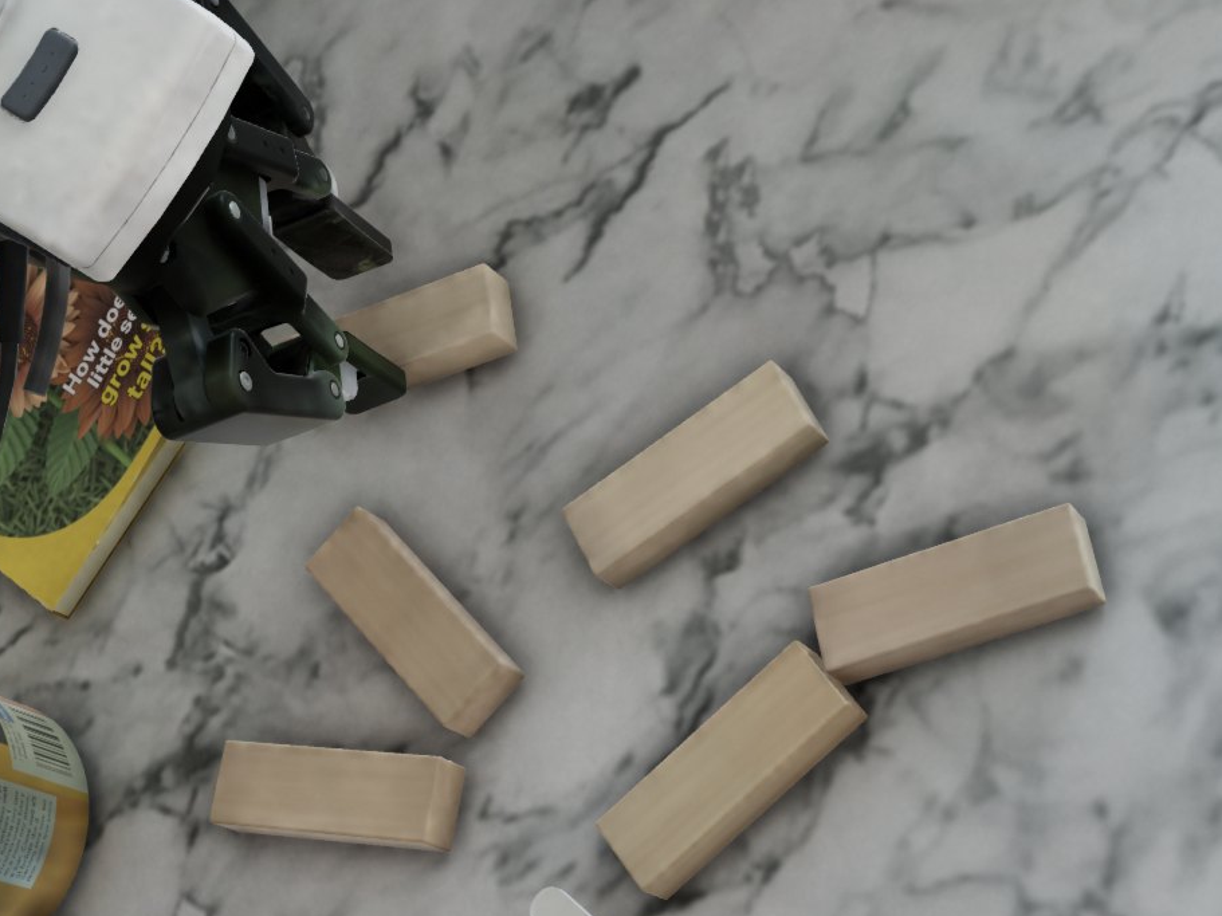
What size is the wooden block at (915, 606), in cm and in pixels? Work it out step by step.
Physical size ≈ 7.7 cm
Edges: (818, 637), (1093, 551)
Size in pixels = sqrt((1093 - 818)^2 + (637 - 551)^2) = 288 px
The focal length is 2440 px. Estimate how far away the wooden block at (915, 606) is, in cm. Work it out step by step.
Distance from the camera = focal length * physical size / size in pixels = 2440 * 7.7 / 288 = 65.2 cm
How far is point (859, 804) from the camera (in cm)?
64.7
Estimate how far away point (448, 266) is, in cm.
76.4
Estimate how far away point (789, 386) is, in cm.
68.2
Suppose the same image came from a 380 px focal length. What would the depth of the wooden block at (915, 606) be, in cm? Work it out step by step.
Distance from the camera = focal length * physical size / size in pixels = 380 * 7.7 / 288 = 10.2 cm
